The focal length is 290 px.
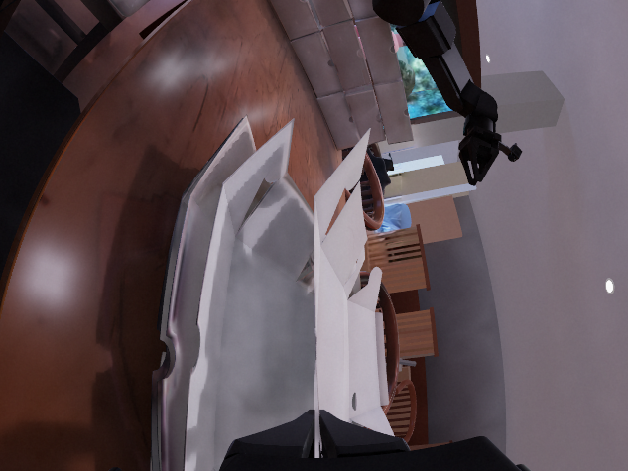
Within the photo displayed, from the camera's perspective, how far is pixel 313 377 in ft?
0.990

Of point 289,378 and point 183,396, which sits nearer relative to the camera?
point 183,396

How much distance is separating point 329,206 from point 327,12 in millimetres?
507

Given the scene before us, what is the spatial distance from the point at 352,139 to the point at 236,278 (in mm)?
621

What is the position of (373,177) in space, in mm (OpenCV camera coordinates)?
(322, -311, 1526)

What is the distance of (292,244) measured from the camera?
26.9 centimetres

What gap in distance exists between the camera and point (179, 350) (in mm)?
119

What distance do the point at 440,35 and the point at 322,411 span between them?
1.893 feet

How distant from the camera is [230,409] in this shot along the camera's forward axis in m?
0.166

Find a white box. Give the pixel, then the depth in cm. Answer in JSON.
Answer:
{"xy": [336, 44], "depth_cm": 51.7}

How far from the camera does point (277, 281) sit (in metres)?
0.260

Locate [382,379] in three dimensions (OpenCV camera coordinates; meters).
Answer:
(0.110, 0.232, 0.419)

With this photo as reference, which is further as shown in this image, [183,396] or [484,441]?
[183,396]

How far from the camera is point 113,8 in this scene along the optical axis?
400mm

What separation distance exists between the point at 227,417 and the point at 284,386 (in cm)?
9.2

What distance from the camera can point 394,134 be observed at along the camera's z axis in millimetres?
682

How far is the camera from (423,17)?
39.3 cm

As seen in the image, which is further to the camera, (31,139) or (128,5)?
(128,5)
